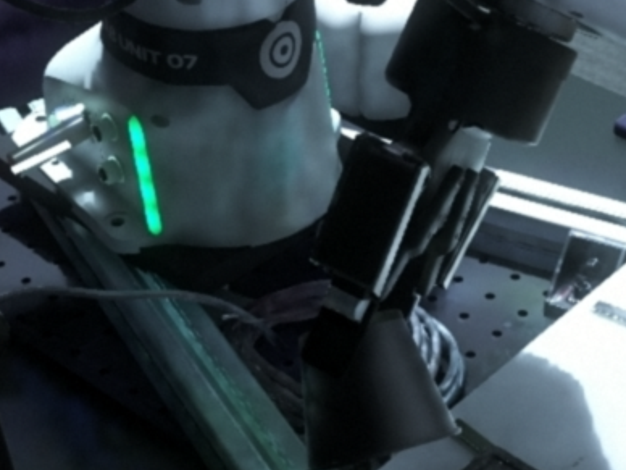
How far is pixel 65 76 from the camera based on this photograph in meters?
1.053

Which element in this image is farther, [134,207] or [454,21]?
[134,207]

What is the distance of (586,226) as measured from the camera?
1.038m

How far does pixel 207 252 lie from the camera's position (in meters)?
1.012

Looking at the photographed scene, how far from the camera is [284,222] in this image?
3.349ft

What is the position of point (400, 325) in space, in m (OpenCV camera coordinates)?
(0.039, 0.040, 0.756)

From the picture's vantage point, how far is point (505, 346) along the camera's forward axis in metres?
1.013

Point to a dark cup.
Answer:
(396, 372)

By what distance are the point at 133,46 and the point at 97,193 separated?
0.122 meters

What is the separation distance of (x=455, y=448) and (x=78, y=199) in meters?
0.307

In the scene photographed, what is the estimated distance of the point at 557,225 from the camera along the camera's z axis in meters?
1.043

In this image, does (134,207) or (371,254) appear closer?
(371,254)

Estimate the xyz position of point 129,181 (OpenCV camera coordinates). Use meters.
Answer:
(-0.109, -0.032, 1.028)

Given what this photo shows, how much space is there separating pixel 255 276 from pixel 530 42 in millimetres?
396

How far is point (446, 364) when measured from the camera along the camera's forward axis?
1002 mm

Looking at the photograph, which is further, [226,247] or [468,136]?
[226,247]

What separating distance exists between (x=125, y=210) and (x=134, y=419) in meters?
0.134

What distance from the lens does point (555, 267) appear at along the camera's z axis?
3.485 feet
